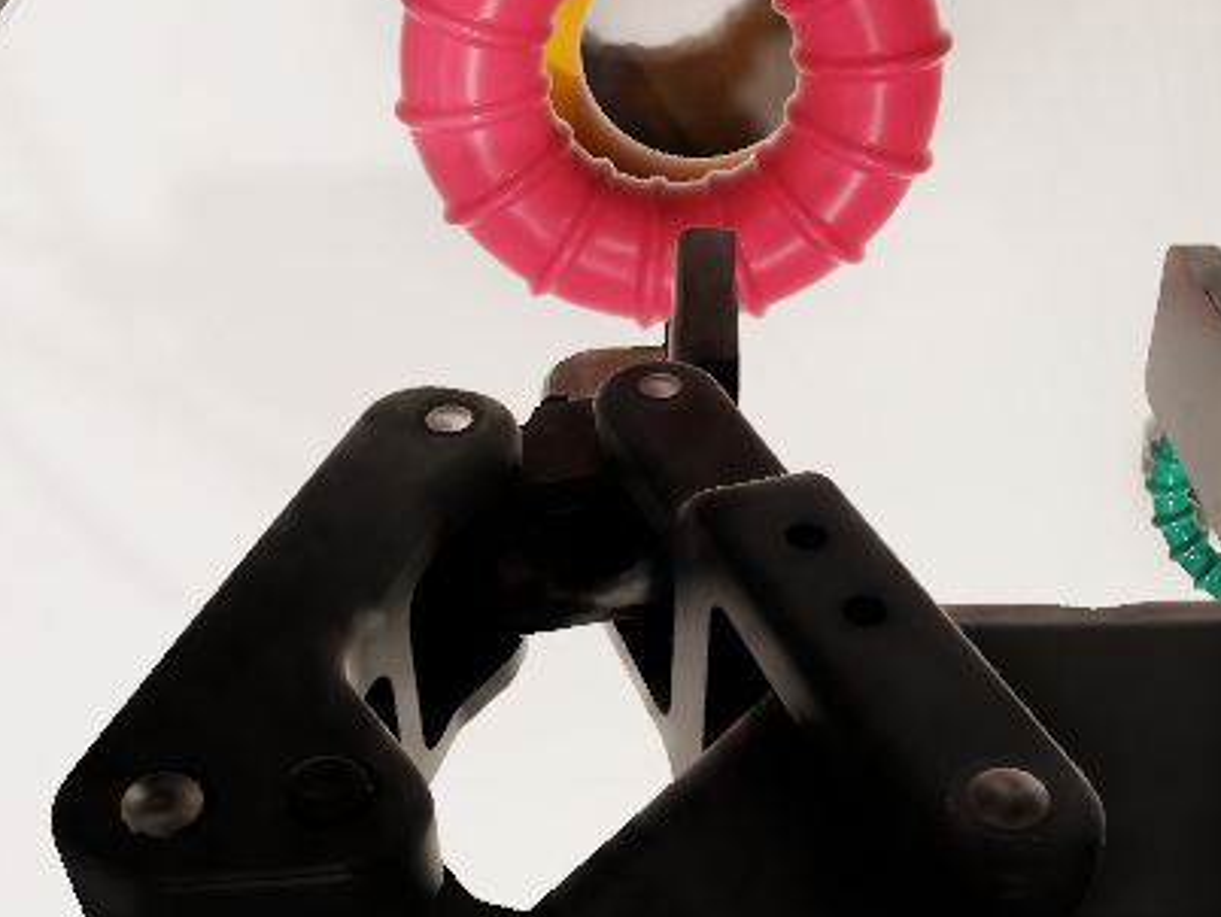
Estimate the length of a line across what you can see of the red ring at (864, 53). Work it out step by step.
Real size: about 9.1 cm
Edge pixels: (401, 87), (946, 30)
Apparent size = sqrt((946 - 401)^2 + (87 - 30)^2) = 548 px
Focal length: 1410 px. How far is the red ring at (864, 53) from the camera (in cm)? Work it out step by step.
Distance = focal length * real size / apparent size = 1410 * 9.1 / 548 = 23.4 cm
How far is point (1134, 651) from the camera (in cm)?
9.5
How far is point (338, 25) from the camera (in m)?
0.276
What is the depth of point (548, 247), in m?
0.240
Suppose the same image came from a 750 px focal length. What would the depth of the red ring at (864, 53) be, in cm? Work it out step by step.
Distance = focal length * real size / apparent size = 750 * 9.1 / 548 = 12.5 cm
